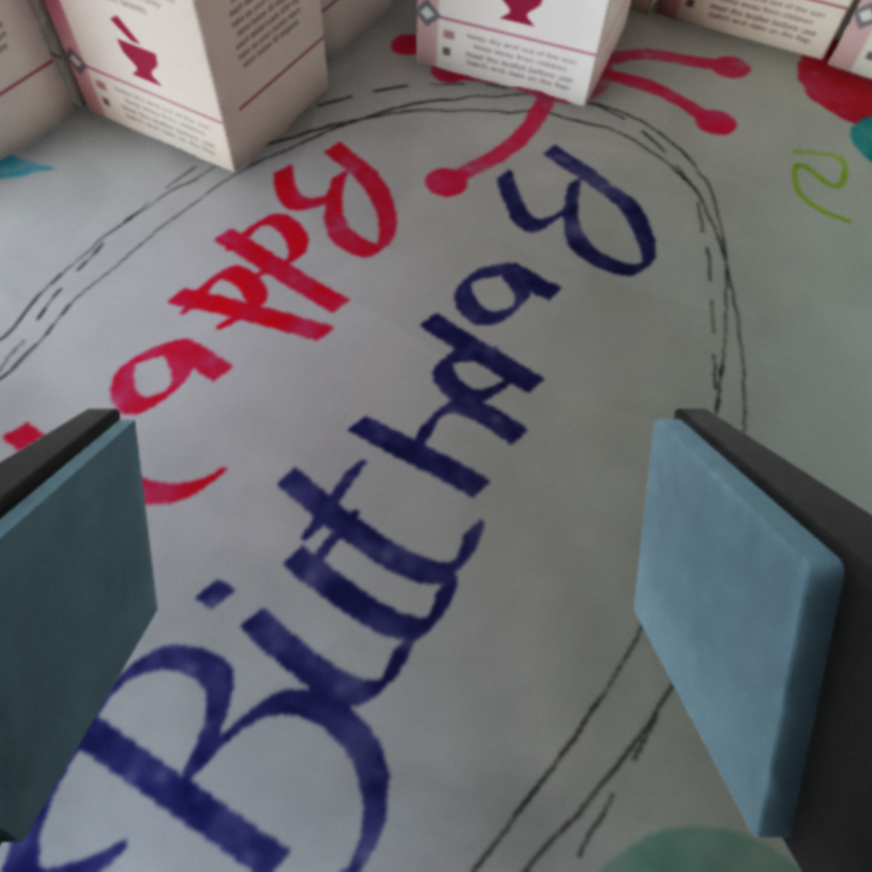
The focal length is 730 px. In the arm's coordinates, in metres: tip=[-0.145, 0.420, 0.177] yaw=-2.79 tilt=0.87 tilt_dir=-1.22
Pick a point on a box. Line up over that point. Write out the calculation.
Box: pixel (38, 3)
Going straight down, the gripper lands at: (400, 662)
Error right in the image ~ -0.120 m
Error up in the image ~ 0.199 m
Image right, in the arm's axes = (cos(yaw), sin(yaw)) = (cos(-2.79), sin(-2.79)) = (-0.939, -0.344)
Image up, in the arm's axes = (-sin(yaw), cos(yaw)) = (0.344, -0.939)
Move = error right * image right + error up * image up = -0.120 * (-0.939, -0.344) + 0.199 * (0.344, -0.939) = (0.181, -0.146) m
Target = tip + move = (-0.145, 0.420) + (0.181, -0.146) = (0.036, 0.274) m
Length of the move = sqrt(0.181**2 + (-0.146)**2) = 0.233 m
Lined up before moving (within 0.02 m)? 0.233 >= 0.02, so no
